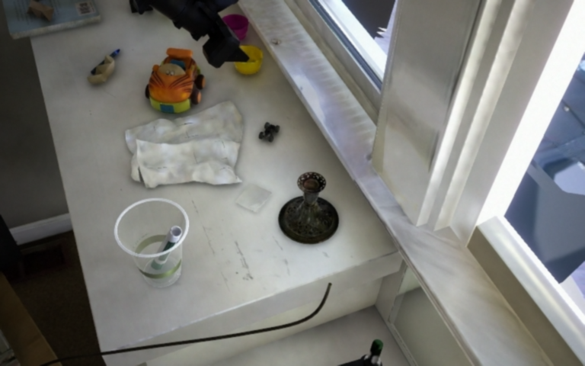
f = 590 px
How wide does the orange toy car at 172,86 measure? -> Approximately 9.9cm
